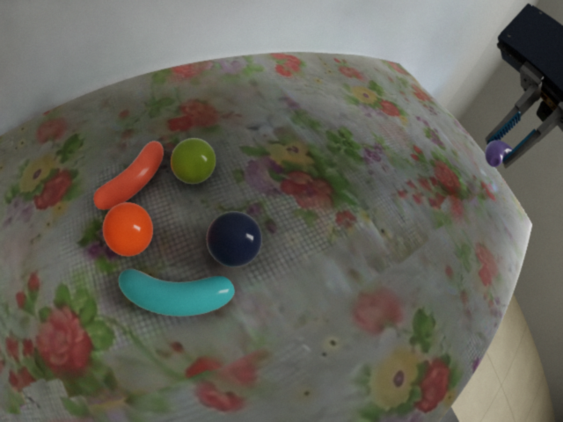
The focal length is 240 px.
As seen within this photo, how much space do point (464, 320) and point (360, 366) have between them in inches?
4.52

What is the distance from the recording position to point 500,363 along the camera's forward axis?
32.31 inches

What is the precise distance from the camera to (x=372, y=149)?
237 millimetres

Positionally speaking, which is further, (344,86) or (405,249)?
(344,86)

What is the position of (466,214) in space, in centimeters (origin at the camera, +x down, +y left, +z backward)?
(0.4, -21.5, -22.6)

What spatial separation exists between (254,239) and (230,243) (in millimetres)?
14

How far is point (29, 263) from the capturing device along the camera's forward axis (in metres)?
0.108

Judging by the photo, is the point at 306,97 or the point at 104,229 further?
the point at 306,97

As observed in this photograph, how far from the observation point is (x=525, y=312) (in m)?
1.010

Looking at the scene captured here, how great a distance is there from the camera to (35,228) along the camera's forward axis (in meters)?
0.122

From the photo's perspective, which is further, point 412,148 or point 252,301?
point 412,148

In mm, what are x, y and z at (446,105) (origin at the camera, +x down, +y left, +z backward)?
(-476, -741, -846)

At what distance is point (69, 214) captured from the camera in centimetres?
13.7

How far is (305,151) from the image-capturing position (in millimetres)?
215

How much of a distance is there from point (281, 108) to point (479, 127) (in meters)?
1.532

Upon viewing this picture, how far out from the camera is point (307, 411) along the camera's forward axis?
10.9 centimetres

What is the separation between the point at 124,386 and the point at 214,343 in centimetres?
6.5
